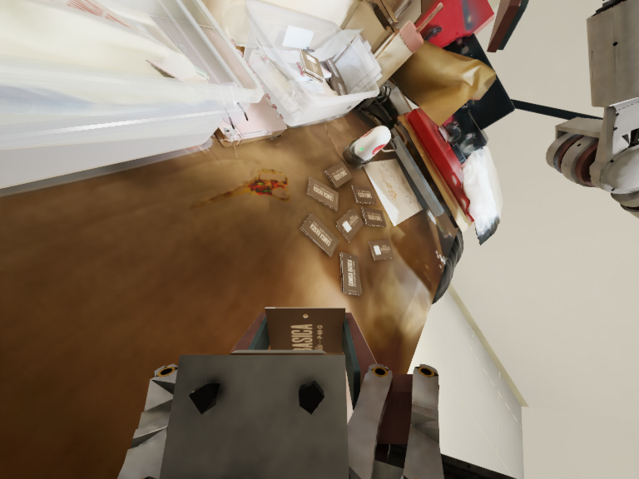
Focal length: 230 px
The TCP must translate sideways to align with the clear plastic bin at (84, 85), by 0.154 metres to the left.
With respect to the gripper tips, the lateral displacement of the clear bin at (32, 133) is 0.210 metres to the left.
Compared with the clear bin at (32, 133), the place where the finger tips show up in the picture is lower.
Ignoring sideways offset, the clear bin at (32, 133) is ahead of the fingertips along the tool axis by 0.028 metres.
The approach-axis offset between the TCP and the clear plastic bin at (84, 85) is 0.016 metres.
